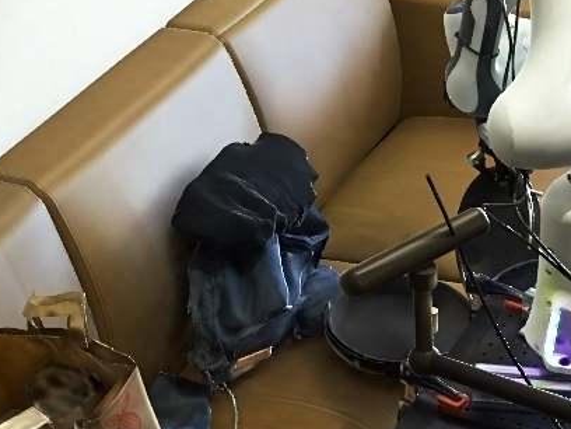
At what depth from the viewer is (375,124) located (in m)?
3.68

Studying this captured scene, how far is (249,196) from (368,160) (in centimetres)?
74.0

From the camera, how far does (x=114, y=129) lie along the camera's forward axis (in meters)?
2.94

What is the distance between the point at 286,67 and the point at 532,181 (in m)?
0.53

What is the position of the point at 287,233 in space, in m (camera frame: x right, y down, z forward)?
(0.004, 0.032, 3.074)

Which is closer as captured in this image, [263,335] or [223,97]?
[263,335]

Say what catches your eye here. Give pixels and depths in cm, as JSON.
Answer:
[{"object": "dark navy clothing", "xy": [255, 178], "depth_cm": 299.4}]

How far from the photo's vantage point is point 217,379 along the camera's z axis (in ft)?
9.81

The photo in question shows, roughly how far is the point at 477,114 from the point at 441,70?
3.579 ft

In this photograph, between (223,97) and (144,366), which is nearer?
(144,366)

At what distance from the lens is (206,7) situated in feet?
10.87

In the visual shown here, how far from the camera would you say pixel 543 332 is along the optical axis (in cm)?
240.7

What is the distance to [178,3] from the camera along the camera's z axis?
10.823 ft

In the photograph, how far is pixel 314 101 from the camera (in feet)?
11.15

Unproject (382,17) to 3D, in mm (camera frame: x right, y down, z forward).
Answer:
(198, -401, 3649)

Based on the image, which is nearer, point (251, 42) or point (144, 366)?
point (144, 366)

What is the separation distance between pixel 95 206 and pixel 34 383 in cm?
43.0

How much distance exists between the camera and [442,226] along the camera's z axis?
1791mm
